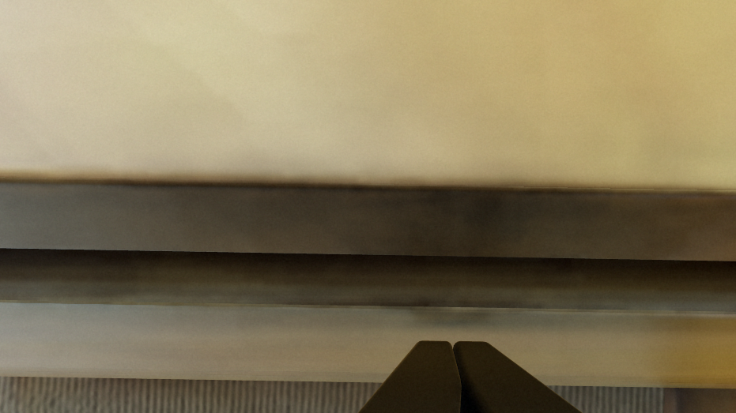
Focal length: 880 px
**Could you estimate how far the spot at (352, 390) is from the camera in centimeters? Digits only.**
78.8

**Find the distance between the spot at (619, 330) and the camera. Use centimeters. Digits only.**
11.2

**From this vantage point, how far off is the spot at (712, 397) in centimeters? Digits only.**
79.4

